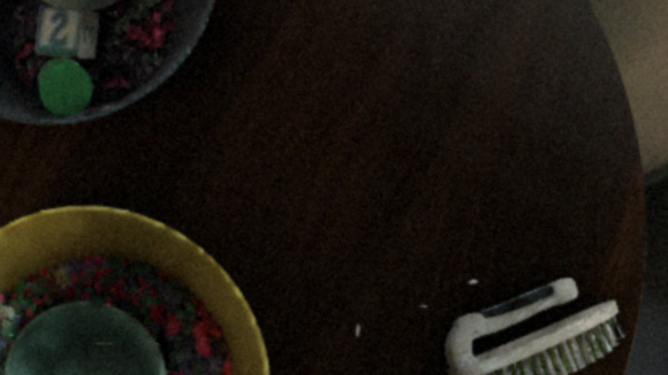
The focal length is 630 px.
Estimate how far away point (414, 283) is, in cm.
35.6
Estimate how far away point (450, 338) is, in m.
0.331
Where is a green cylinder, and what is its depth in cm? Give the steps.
Position in the image: (59, 86)
Edges: (38, 86), (92, 86)
Size in pixels = 92 − 38 = 54 px
True size ≈ 2.9 cm
Distance = focal length × true size ÷ size in pixels = 630 × 2.9 ÷ 54 = 33.8 cm
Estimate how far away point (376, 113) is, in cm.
39.1
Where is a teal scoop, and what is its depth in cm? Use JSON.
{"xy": [93, 358], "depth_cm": 31.9}
